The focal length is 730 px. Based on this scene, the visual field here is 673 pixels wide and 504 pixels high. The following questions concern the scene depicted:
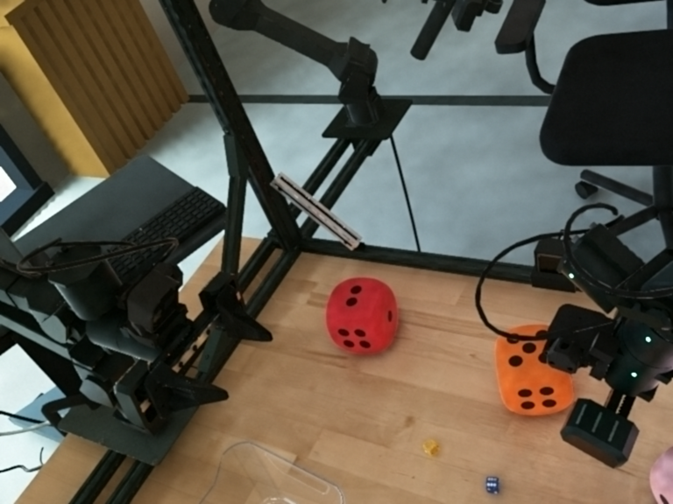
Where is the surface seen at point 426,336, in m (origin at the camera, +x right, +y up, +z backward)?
(0.124, -0.117, -1.011)

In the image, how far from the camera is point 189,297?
48.61 inches

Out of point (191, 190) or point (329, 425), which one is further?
point (191, 190)

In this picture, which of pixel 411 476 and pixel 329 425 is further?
pixel 329 425

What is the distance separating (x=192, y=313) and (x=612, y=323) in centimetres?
70.6

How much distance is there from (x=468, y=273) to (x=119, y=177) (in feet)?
3.929

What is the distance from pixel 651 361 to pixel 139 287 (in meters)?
0.489

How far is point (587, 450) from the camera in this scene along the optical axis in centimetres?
68.5

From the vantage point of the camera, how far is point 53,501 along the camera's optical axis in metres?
1.006

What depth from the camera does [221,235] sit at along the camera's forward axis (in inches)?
104.04

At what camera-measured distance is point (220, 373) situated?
108.3 cm

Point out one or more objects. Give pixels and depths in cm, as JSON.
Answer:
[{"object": "large red die", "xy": [367, 299], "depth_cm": 98.2}]

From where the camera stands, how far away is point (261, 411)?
100.6 centimetres

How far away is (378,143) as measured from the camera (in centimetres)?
143.6

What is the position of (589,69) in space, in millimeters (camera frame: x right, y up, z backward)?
(609, 440, -1767)

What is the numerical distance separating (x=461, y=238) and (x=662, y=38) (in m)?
0.783

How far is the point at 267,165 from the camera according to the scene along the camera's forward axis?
112.2cm
